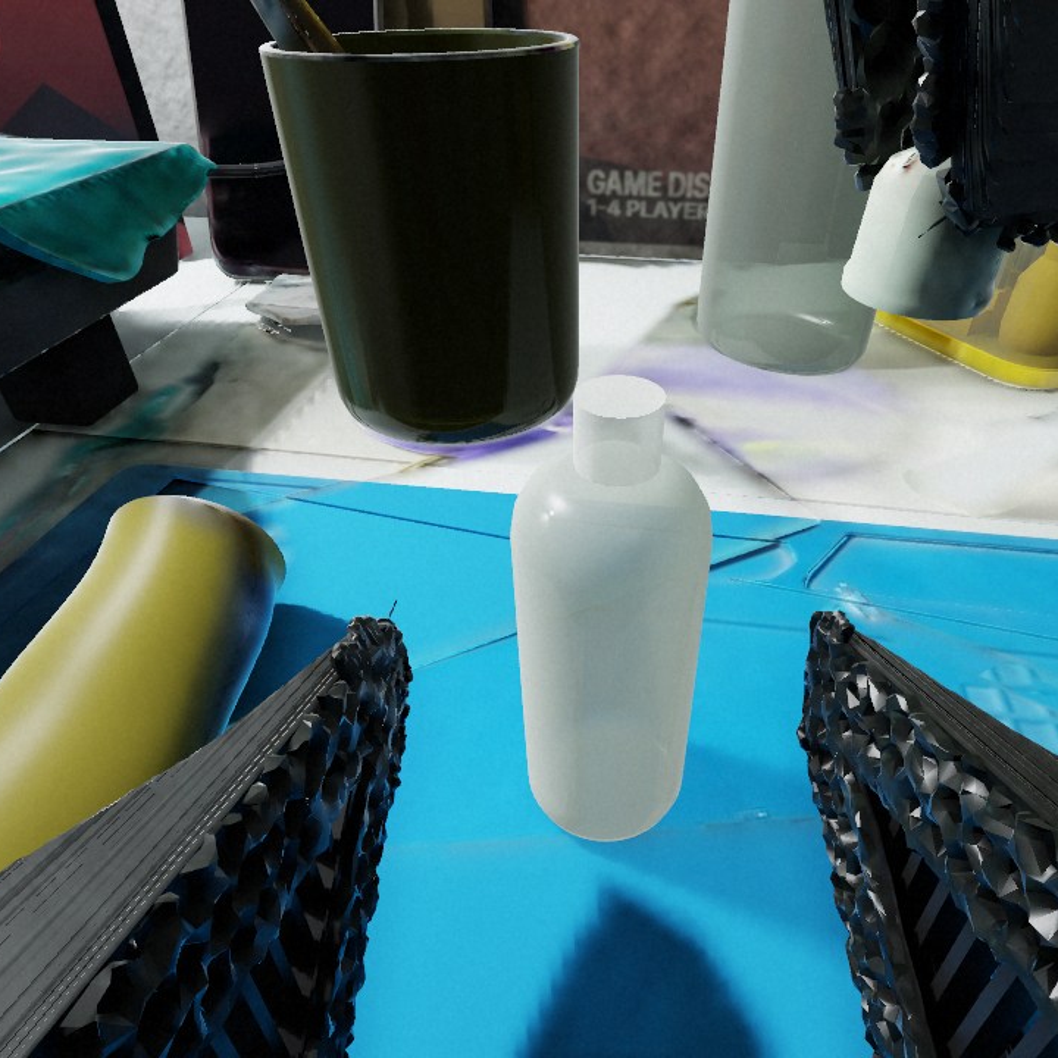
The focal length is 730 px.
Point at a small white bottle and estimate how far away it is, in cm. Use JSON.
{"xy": [625, 732], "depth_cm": 10.3}
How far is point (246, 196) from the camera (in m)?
0.329
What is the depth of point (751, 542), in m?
0.185
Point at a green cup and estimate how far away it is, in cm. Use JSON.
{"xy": [410, 124], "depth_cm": 16.7}
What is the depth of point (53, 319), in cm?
21.0
